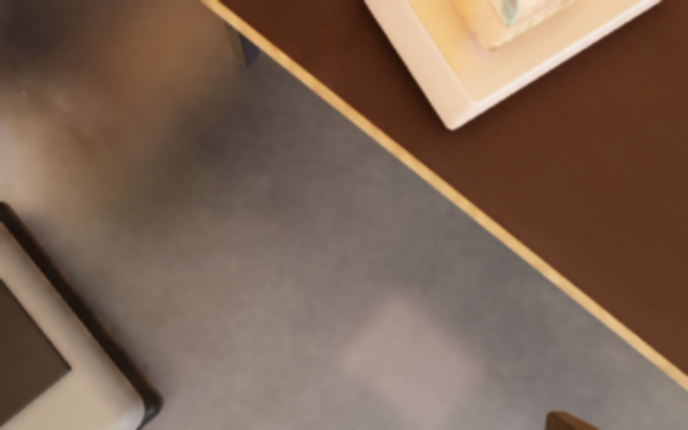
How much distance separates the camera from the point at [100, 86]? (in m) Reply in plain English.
It's 1.23 metres away.
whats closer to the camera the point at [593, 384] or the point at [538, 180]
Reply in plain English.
That's the point at [538, 180].
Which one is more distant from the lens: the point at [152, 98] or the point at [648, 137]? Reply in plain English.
The point at [152, 98] is farther.
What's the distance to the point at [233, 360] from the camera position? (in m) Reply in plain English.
Its depth is about 1.20 metres.
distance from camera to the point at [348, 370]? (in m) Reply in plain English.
I'd say 1.21 metres.
